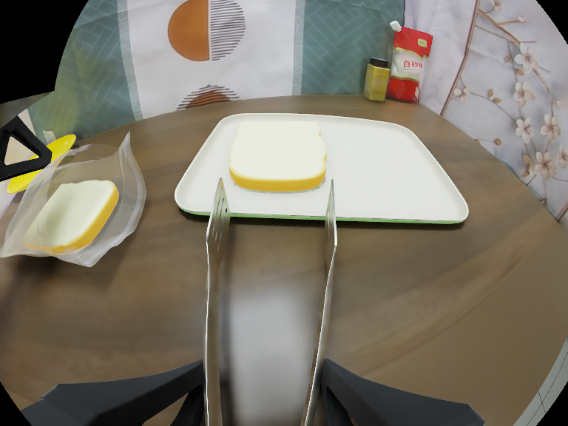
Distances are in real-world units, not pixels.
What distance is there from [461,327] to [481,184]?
23.6 centimetres

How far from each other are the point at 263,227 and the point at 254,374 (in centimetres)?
11.4

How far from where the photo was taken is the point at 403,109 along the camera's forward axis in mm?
433

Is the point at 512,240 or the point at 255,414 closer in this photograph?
the point at 255,414

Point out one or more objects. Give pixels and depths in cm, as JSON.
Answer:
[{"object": "white bread slice", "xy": [292, 142], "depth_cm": 25.5}, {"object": "yellow spice bottle", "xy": [373, 86], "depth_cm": 42.7}, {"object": "clear plastic bag", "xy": [76, 168], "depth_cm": 22.8}, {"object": "clear plastic film", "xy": [130, 221], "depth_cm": 18.3}]

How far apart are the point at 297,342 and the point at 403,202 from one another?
165 millimetres

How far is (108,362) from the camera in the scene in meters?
0.10

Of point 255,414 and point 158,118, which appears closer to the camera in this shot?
point 255,414

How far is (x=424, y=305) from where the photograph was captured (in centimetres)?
13.4

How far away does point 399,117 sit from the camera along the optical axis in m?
0.39

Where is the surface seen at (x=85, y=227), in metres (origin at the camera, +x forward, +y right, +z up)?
(0.160, -0.191, -0.014)

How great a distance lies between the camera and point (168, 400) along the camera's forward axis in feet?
0.16

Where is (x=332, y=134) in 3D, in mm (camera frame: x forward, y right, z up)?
(305, 69, 112)

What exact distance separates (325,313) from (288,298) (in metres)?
0.05

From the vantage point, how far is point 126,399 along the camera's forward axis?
0.03m

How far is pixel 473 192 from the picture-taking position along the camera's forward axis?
0.745 ft

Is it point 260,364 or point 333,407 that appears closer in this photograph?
point 333,407

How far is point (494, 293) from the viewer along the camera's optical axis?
0.428ft
